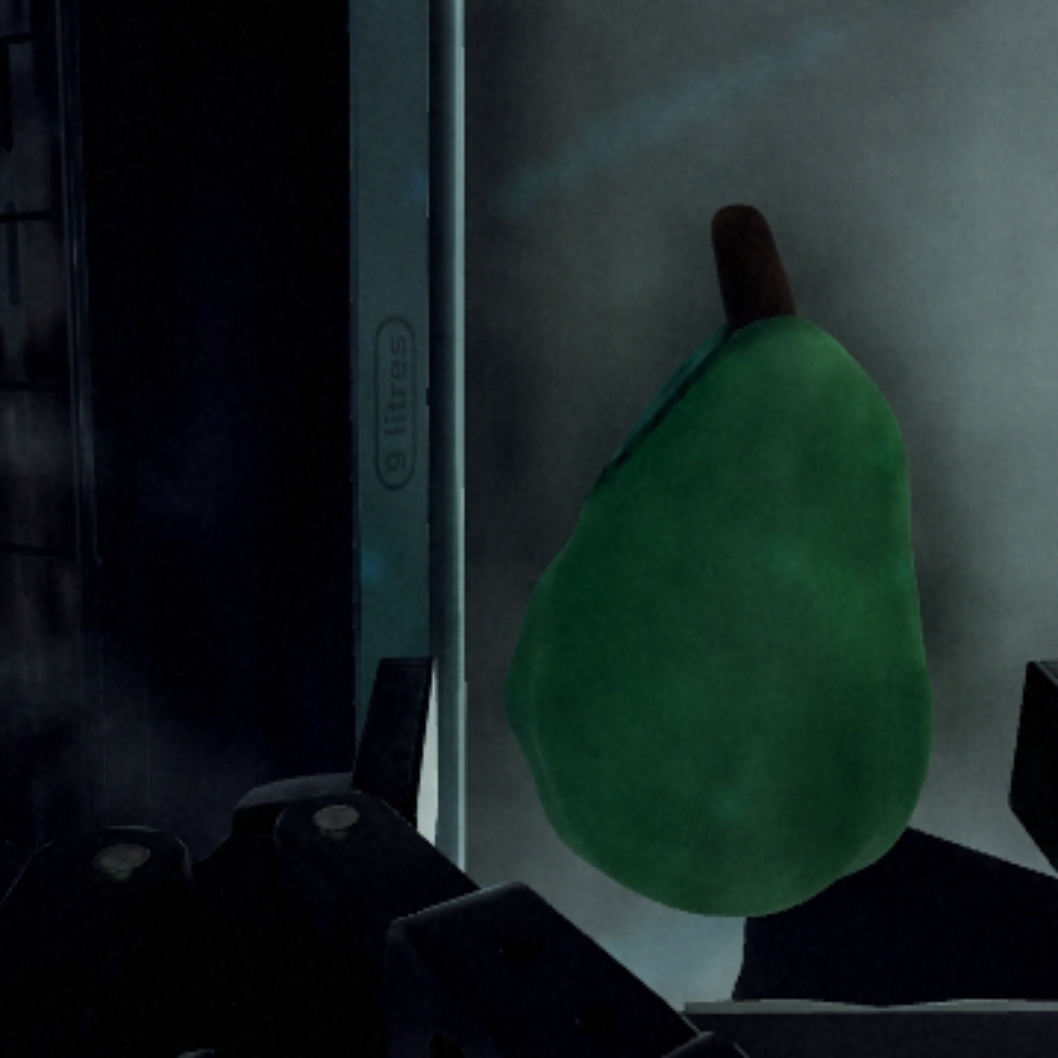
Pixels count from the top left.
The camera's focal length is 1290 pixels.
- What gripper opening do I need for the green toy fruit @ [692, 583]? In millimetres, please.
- I'd estimate 51 mm.
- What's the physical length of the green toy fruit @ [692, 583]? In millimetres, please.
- Roughly 74 mm.
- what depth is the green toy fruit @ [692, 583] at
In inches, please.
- It's 6.4 in away.
